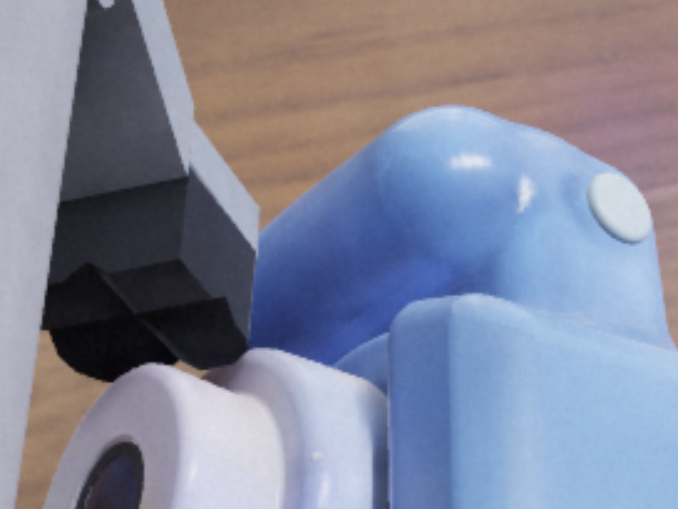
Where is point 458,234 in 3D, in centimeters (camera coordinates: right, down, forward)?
(1.1, -0.2, 17.3)

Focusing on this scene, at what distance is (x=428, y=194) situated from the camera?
173 millimetres

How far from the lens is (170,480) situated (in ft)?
0.50

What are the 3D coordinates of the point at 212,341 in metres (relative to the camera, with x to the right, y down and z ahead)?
(-0.011, 0.008, 0.166)

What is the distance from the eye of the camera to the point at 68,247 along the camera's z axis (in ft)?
0.53

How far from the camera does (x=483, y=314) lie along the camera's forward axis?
151 mm

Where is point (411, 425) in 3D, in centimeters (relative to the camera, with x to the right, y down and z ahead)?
(0.6, 1.4, 15.1)

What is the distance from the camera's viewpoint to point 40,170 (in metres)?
0.12

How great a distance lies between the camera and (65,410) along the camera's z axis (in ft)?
1.03

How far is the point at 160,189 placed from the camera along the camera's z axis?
0.526ft

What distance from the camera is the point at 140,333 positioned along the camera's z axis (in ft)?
0.55

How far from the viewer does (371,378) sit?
0.553ft
